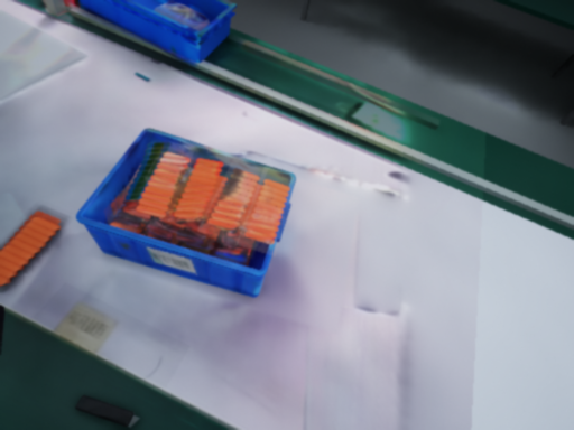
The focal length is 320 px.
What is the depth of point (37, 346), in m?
0.615
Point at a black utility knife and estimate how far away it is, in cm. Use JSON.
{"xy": [122, 417], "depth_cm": 56.7}
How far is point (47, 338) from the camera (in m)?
0.625
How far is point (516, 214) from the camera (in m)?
1.055
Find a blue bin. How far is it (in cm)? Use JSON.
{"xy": [216, 270], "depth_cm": 66.3}
